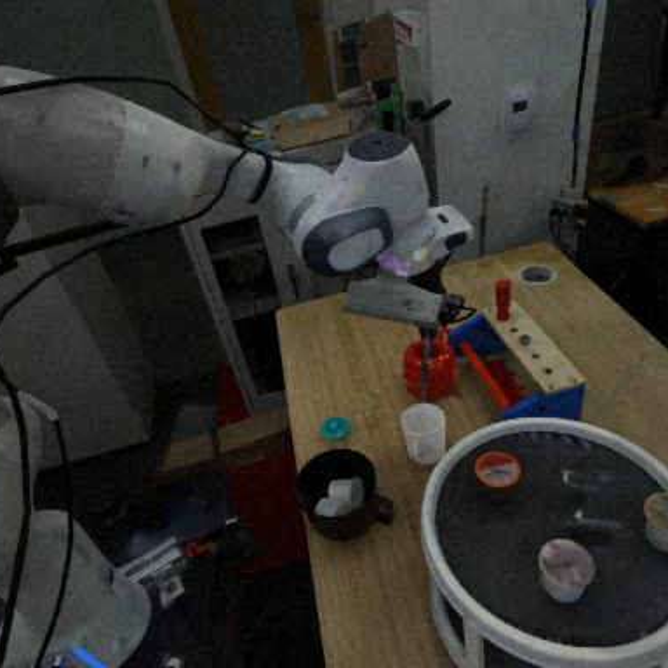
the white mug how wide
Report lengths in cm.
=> Somewhere near 6.8cm.
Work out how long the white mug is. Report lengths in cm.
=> 10.3cm end to end.
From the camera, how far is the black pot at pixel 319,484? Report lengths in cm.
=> 88.5cm, roughly.
